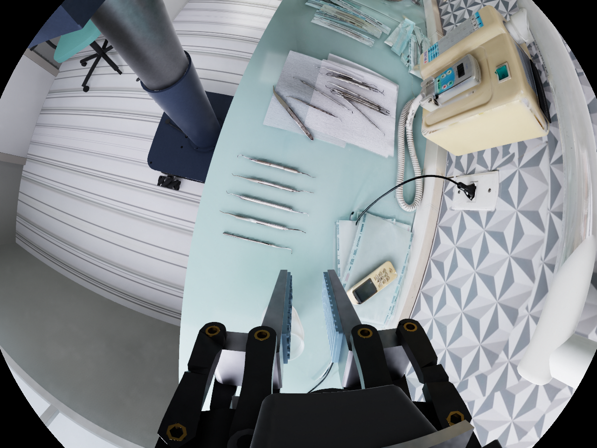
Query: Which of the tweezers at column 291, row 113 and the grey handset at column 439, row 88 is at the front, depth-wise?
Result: The grey handset.
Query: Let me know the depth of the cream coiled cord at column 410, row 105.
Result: 481 mm.
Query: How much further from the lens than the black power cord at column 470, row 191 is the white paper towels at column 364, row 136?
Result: 117 mm.
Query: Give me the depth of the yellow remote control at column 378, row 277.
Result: 447 mm.
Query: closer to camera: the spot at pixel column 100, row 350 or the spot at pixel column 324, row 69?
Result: The spot at pixel column 324, row 69.
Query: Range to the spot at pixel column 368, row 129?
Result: 478 mm.
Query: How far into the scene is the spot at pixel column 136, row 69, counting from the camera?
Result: 322 mm.
